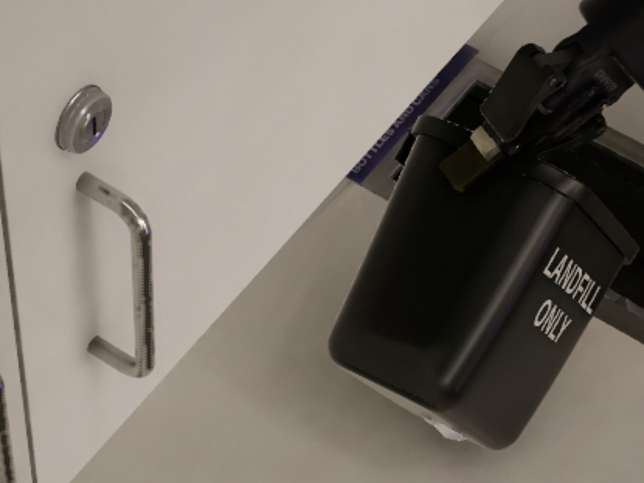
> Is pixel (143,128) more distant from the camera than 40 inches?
no
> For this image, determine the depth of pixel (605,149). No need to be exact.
~63 inches
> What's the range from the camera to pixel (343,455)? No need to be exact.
~56 inches
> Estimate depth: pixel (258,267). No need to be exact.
~37 inches
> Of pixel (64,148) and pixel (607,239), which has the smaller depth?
pixel (64,148)
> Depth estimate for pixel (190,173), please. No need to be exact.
~32 inches
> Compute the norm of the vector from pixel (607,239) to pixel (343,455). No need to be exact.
~9 inches
